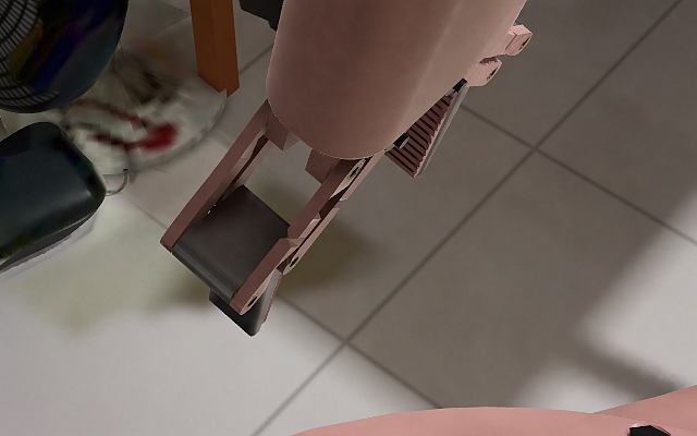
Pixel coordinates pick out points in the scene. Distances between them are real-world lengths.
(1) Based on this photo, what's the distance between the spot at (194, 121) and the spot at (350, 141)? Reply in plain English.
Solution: Somewhere around 145.1 centimeters.
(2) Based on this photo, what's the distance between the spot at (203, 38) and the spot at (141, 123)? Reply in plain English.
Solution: Somewhere around 14.0 centimeters.
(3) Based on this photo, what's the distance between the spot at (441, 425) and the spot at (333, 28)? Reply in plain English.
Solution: Somewhere around 21.2 centimeters.
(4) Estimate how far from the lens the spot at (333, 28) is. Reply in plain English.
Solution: Roughly 31.1 centimeters.
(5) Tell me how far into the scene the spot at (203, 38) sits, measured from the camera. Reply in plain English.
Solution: 175.0 centimeters.
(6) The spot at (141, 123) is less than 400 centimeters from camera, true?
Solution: Yes.
